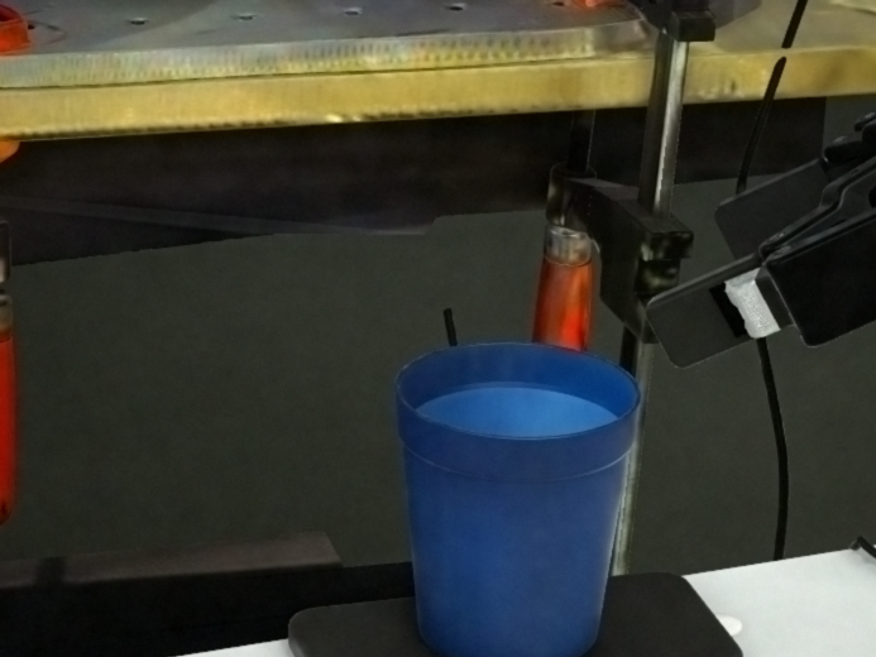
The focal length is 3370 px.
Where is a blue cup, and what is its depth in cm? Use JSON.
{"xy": [478, 524], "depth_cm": 101.9}
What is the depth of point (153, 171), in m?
1.273
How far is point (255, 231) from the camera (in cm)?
129.5
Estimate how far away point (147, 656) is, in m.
2.185
